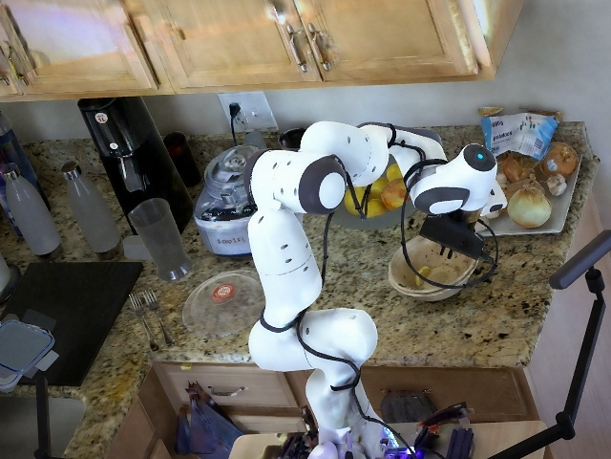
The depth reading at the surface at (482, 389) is 15.0 feet.
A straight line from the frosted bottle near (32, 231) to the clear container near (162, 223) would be 1.3 feet long.
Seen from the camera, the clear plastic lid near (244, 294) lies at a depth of 15.8 feet.
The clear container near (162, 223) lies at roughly 16.0 feet from the camera.
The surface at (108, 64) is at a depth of 15.4 feet.
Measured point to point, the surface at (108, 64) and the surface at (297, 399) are 2.9 feet apart.
